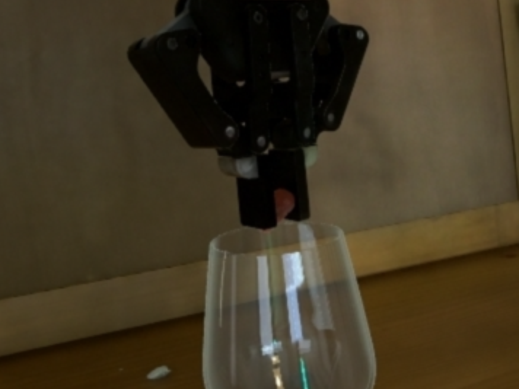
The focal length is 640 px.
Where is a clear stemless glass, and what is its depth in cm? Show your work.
Position in the image: (271, 299)
Opposite edges: (202, 352), (368, 329)
Apparent span = √((368 − 202)² + (352 − 329)²) = 168 px
Real span ≈ 8.3 cm
Distance from the camera = focal length × real span ÷ apparent span = 640 × 8.3 ÷ 168 = 31.6 cm
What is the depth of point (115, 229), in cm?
52.7
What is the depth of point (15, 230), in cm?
50.1
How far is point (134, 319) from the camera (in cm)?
53.1
